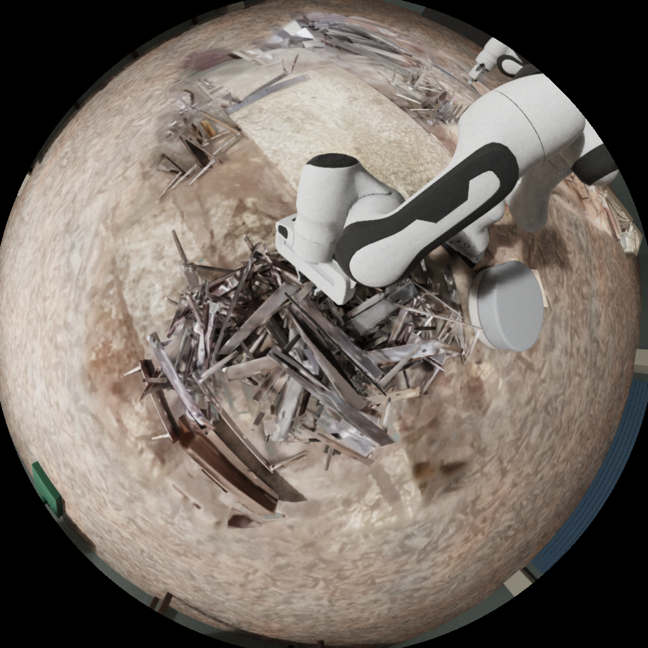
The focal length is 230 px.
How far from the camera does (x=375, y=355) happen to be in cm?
55.3

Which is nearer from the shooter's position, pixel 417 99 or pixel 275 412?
pixel 275 412

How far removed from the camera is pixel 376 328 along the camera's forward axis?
0.581 metres

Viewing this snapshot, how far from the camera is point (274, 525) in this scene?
717mm

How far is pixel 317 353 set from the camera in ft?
1.706

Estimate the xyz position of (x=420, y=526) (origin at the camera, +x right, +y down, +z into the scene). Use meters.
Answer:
(0.488, 1.026, 0.765)

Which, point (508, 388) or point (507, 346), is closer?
point (507, 346)

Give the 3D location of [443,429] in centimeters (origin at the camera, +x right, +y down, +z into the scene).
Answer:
(47.8, 42.0, 76.3)

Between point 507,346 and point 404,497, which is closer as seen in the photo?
point 507,346

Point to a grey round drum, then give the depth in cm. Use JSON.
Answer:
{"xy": [495, 299], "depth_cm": 61.8}

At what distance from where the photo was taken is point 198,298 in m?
0.589

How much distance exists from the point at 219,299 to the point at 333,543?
1172 mm

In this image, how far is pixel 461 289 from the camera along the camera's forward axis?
77.6cm

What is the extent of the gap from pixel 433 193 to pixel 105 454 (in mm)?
1578

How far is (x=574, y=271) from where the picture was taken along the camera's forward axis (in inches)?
33.59

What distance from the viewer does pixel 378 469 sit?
0.745 meters

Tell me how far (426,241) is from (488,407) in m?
0.953

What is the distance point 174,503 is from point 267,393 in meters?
0.868
